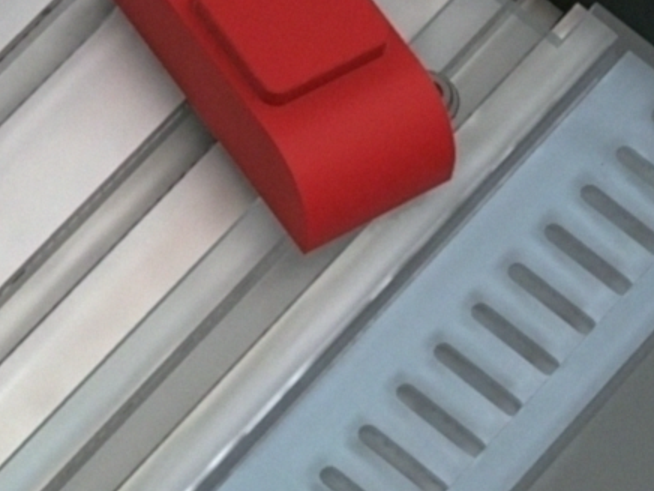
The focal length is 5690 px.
Prompt: Does the spot at pixel (87, 367) sit beyond the 200 cm mark from the camera? (Y/N)
Response: N

Prompt: distance camera the spot at pixel (3, 216)
(Unit: centimeters)
Response: about 99.3 cm

Prompt: How far is the spot at pixel (383, 183) from me, looking through this camera, in centimeters?
Response: about 99.2 cm

Prompt: What's the z-distance of the spot at pixel (29, 147) from the camera, in centimeters?
Response: about 100.1 cm

Prompt: Find the distance between the spot at pixel (87, 367) and the spot at pixel (197, 74). (Unit: centimeters)
Response: about 5.7 cm

Prompt: The spot at pixel (212, 12) closer than 50 cm to the lens? (Y/N)
Response: N

